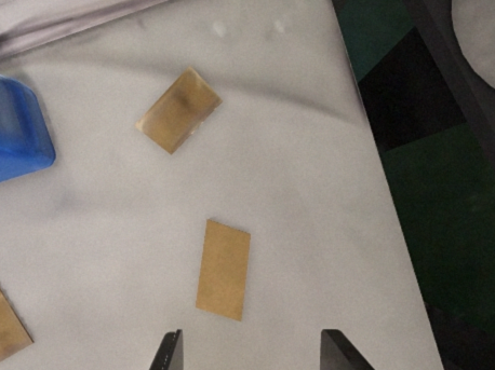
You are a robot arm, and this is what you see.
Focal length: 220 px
- Is the arm lined up on the tan rectangular card at (226, 251), give or take 4 centimeters?
= Yes
- In 3D, how far are the fingertips from the point at (117, 17)? Use centimeters. Just the number.
= 25.3
- By how much should the gripper move forward to bring its tips level with the tan rectangular card at (226, 251)? Use centimeters. Just the number.
= 10.0
